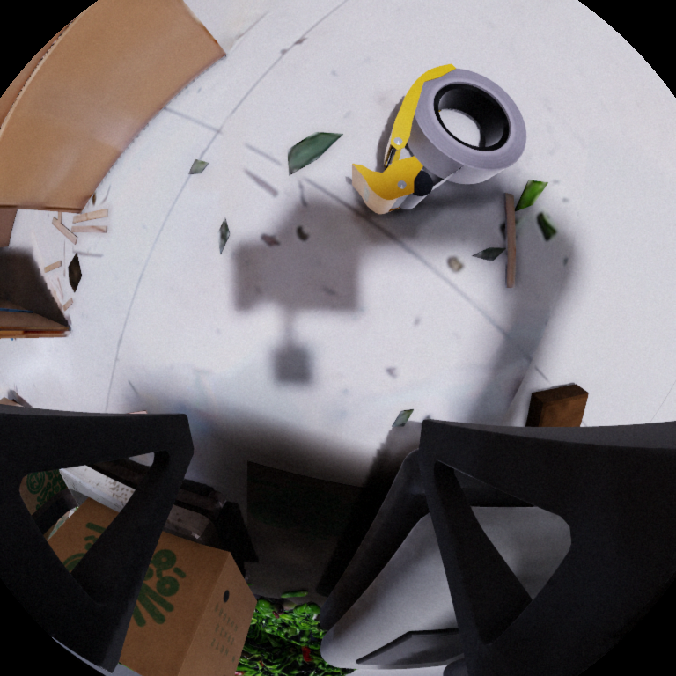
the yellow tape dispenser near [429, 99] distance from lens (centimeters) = 17.1
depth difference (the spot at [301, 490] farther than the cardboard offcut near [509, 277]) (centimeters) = 9.9
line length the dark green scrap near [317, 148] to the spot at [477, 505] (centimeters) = 37.6
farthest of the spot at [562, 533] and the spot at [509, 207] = spot at [509, 207]
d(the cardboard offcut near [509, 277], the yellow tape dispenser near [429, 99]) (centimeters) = 18.6
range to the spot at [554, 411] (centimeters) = 25.4
